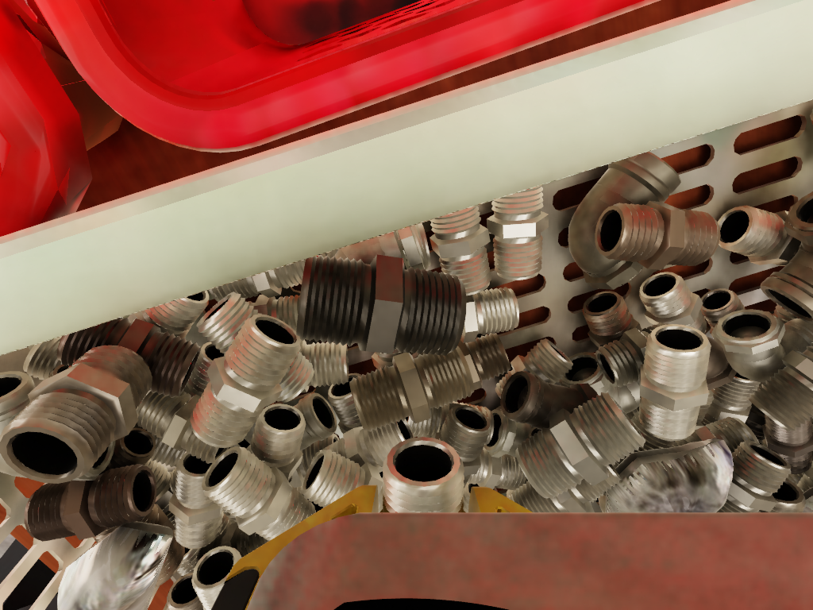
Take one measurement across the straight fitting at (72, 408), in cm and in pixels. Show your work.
Actual size ≈ 2.7 cm
Endpoints: (45, 379), (107, 446)
Apparent size = √((107 - 45)² + (446 - 379)²) = 91 px
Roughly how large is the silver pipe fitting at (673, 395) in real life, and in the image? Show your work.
Actual size ≈ 4.5 cm
Endpoints: (671, 440), (677, 324)
Apparent size = √((677 - 671)² + (440 - 324)²) = 116 px
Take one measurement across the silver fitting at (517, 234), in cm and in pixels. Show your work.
Actual size ≈ 2.0 cm
Endpoints: (493, 239), (544, 230)
Apparent size = √((544 - 493)² + (239 - 230)²) = 52 px
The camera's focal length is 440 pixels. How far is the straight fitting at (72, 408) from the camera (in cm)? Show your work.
Depth = focal length · actual size / apparent size = 440 · 2.7 / 91 = 13.1 cm
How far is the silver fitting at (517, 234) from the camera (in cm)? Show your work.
Depth = focal length · actual size / apparent size = 440 · 2.0 / 52 = 16.9 cm
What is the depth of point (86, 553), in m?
0.166
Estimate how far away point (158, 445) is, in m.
0.194
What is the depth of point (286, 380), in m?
0.161
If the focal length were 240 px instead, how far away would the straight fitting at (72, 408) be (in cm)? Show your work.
Depth = focal length · actual size / apparent size = 240 · 2.7 / 91 = 7.1 cm
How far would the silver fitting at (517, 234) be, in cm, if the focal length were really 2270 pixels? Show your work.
Depth = focal length · actual size / apparent size = 2270 · 2.0 / 52 = 87.3 cm
